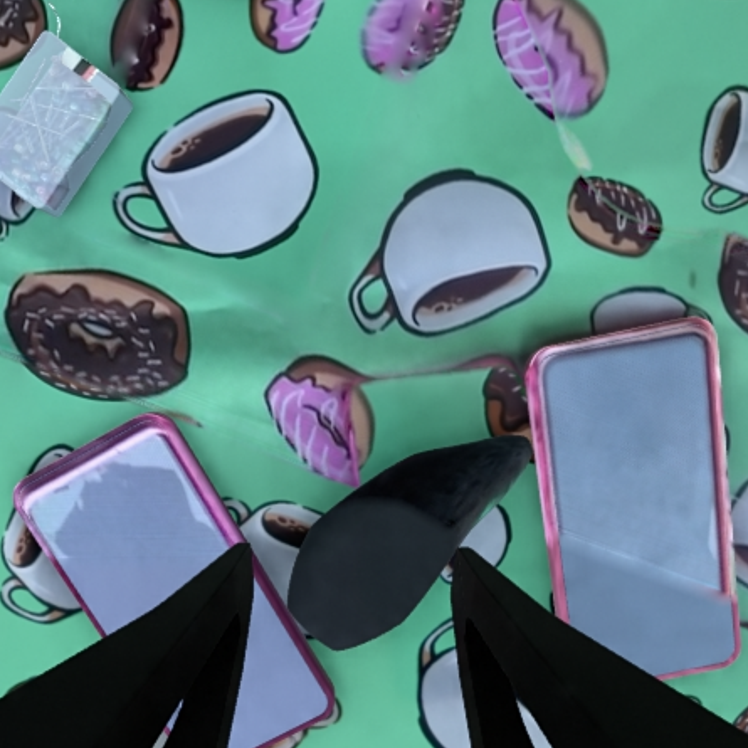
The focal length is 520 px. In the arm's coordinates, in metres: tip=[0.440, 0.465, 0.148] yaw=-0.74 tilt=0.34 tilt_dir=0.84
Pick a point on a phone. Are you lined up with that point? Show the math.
Phone: pixel (663, 555)
Spot straight below the gripper: (353, 460)
Error right in the image ≈ 0.143 m
Error up in the image ≈ -0.039 m
Image right, in the arm's axes = (cos(yaw), sin(yaw)) = (cos(-0.74), sin(-0.74)) = (0.738, -0.674)
Image up, in the arm's axes = (-sin(yaw), cos(yaw)) = (0.674, 0.738)
Move = error right * image right + error up * image up = 0.143 * (0.738, -0.674) + (-0.039) * (0.674, 0.738) = (0.079, -0.125) m
Goal = tip + move = (0.440, 0.465) + (0.079, -0.125) = (0.519, 0.340) m
Length of the move = sqrt(0.079^2 + (-0.125)^2) = 0.148 m
Lined up (within 0.02 m)? 0.148 >= 0.02, so no
